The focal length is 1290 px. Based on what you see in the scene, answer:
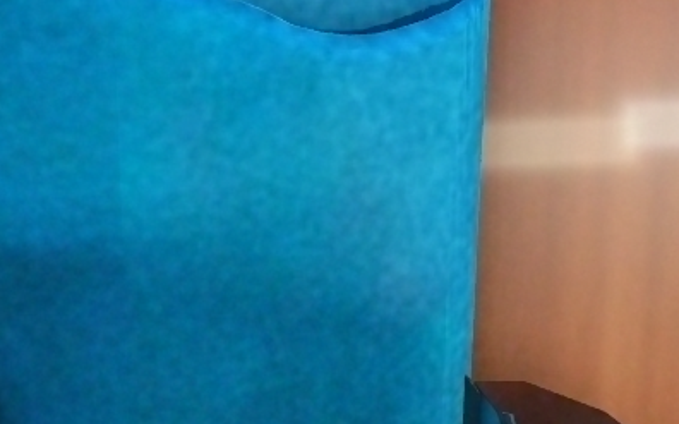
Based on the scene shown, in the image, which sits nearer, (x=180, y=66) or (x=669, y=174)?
(x=180, y=66)

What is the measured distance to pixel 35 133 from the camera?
117mm

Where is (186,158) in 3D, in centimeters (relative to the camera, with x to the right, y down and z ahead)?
(-1.4, -0.5, 12.0)

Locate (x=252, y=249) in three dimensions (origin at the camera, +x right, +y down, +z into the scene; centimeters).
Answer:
(-0.8, 0.4, 12.5)

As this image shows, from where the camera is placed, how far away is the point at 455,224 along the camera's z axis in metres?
0.13

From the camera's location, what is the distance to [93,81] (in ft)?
0.38

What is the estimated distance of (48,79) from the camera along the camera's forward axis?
0.11m

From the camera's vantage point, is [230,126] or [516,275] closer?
[230,126]

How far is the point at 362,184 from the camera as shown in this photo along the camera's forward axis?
12.6 centimetres

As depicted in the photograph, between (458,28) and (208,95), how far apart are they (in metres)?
0.03

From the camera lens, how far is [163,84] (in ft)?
0.38

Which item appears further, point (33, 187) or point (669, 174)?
point (669, 174)

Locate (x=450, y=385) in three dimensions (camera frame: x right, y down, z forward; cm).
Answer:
(1.2, 1.8, 13.8)

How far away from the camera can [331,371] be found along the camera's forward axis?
0.13 meters

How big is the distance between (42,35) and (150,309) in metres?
0.03

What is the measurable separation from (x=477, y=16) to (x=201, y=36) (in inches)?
1.14

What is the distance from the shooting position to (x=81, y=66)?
4.48 inches

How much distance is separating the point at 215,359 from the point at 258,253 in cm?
1.2

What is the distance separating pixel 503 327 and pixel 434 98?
0.03 metres

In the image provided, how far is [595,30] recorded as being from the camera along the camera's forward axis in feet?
0.45

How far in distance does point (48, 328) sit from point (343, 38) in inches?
1.56
